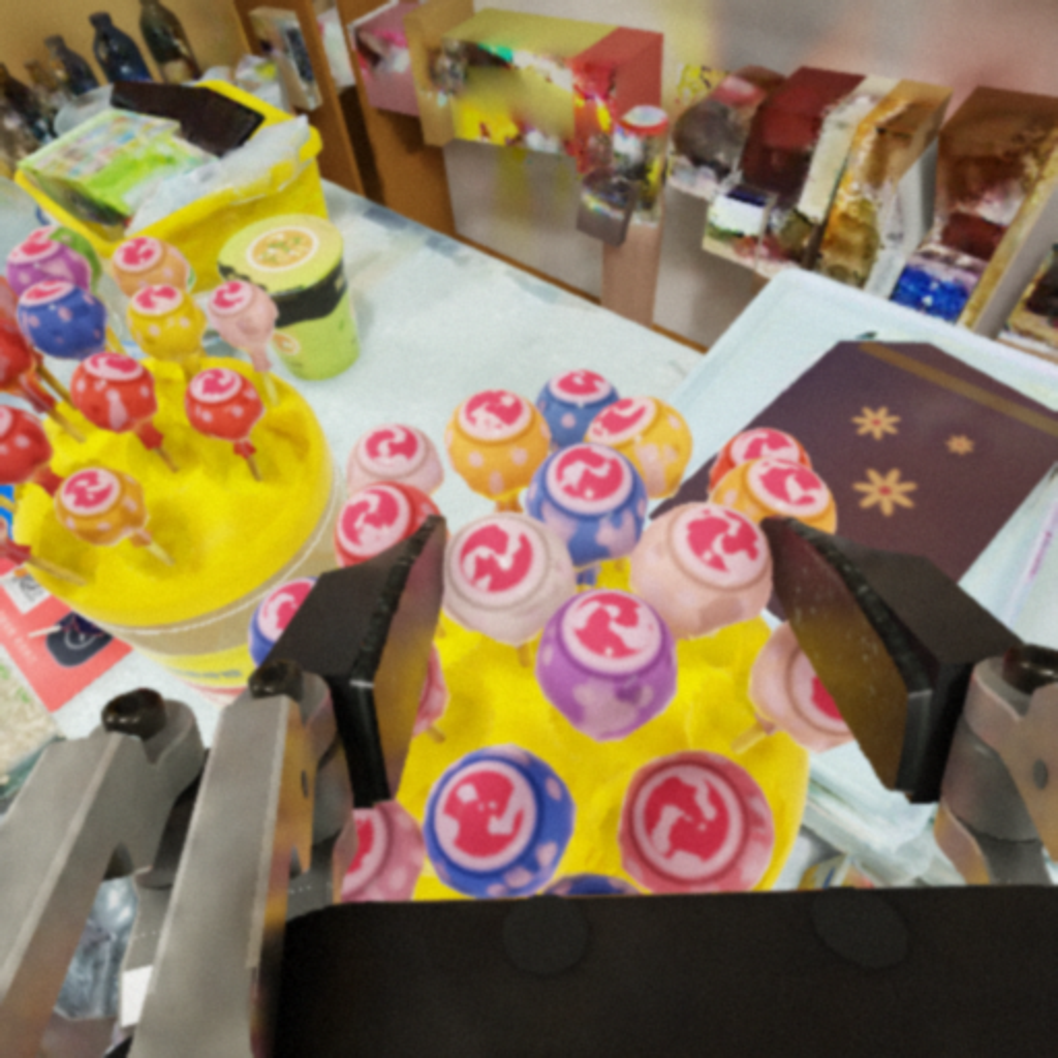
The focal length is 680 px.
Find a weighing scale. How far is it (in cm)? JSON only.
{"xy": [761, 356], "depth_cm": 48.2}
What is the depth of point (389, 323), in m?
0.70
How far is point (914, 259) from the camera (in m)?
1.04
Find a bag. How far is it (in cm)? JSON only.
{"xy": [275, 145], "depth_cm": 66.5}
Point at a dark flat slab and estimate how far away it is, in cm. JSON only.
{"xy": [220, 122], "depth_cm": 66.6}
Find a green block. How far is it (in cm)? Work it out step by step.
Location: (151, 149)
Endpoints: (56, 201), (175, 121)
Apparent span = √((175 − 56)² + (201 − 121)²) = 143 px
Physical span ≈ 13.9 cm
Depth = focal length × physical span ÷ apparent span = 680 × 13.9 ÷ 143 = 66.1 cm
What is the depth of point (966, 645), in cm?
7.7
